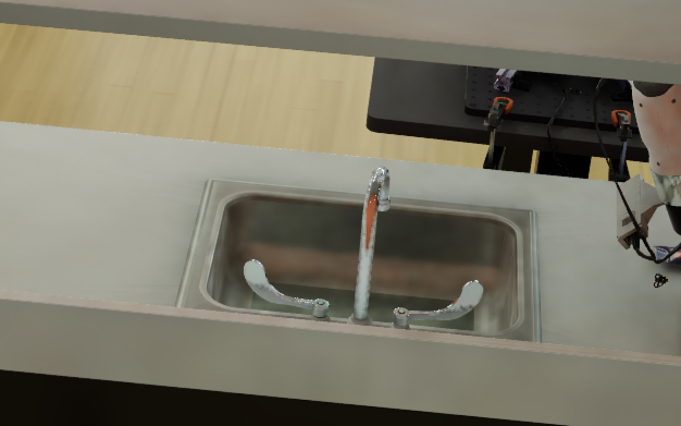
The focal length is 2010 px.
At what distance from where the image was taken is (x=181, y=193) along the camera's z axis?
2.876m

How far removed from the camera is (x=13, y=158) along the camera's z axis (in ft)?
9.600

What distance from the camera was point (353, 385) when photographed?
2.460 metres

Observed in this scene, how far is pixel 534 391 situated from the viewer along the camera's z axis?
2447mm

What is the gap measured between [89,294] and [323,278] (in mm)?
411

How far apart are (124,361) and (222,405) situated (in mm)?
134

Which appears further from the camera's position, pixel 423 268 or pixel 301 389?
pixel 423 268

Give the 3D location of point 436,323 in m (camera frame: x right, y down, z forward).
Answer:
(0.136, 0.155, 2.841)

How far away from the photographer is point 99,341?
2.452 metres

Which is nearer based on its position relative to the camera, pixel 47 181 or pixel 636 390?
pixel 636 390

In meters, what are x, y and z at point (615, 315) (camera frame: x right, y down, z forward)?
(0.367, 0.137, 2.686)

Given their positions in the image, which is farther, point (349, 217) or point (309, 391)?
point (349, 217)

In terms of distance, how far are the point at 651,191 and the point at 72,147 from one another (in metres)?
0.864

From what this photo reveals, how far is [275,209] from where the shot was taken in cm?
289.3

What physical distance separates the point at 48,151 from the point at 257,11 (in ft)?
2.598

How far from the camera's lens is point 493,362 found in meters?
2.429

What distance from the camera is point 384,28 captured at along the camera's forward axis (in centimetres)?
223.1
